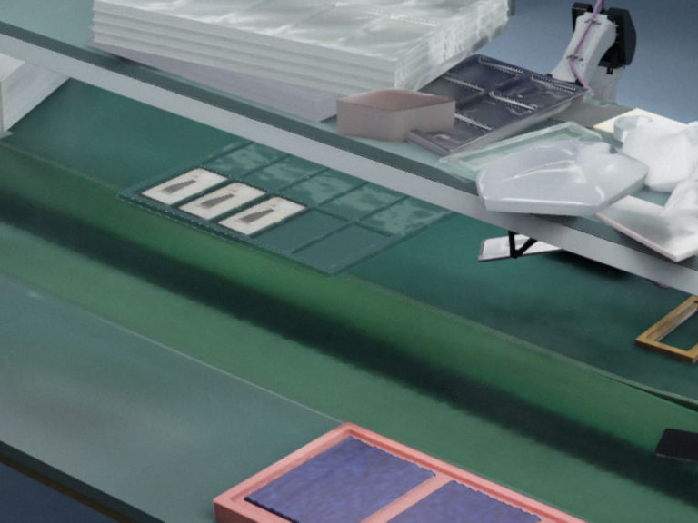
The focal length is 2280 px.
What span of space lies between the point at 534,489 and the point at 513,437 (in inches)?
6.06

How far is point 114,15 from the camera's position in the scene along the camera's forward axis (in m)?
3.518

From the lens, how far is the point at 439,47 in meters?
3.419

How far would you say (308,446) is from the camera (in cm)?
334.7

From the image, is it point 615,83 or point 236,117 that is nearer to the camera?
point 236,117

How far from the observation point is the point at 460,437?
3.448m

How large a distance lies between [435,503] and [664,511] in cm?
33.5

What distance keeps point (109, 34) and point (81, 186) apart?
0.786m

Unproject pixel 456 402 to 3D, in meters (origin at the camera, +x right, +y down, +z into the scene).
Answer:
(0.167, 0.220, 3.545)

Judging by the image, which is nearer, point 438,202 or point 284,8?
point 438,202

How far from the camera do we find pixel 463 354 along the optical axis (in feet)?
12.105

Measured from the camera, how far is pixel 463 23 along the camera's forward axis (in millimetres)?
3474

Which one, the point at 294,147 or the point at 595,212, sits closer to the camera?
the point at 595,212

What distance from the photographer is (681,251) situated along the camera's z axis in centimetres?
294.0

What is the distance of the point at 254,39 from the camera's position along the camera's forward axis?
340.3 cm

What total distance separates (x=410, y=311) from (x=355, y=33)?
23.88 inches

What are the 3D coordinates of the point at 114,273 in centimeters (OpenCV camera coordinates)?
(-40.4, 2.1, 394.3)
